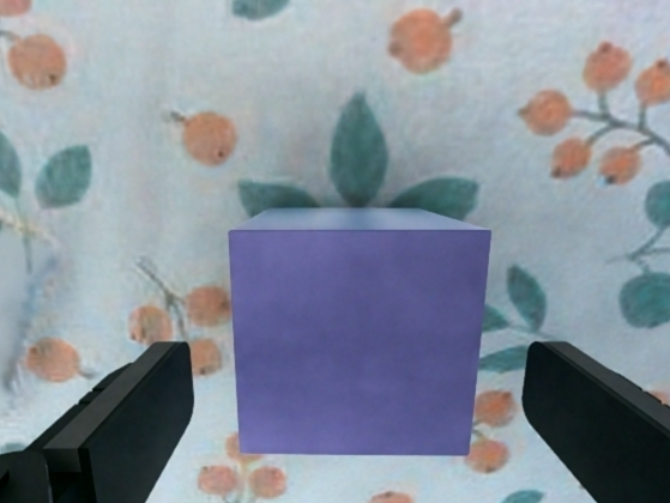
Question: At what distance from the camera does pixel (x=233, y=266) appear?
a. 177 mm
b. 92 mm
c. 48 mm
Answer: b. 92 mm

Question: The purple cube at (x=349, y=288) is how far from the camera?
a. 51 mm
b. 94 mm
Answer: b. 94 mm

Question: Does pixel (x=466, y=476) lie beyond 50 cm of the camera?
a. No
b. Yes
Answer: a. No

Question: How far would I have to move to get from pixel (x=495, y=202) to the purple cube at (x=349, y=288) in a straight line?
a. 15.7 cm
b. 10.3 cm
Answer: b. 10.3 cm

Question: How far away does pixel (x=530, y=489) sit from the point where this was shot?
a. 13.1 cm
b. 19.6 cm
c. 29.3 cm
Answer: b. 19.6 cm

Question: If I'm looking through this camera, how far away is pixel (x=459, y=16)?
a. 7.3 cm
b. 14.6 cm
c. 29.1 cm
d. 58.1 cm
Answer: b. 14.6 cm

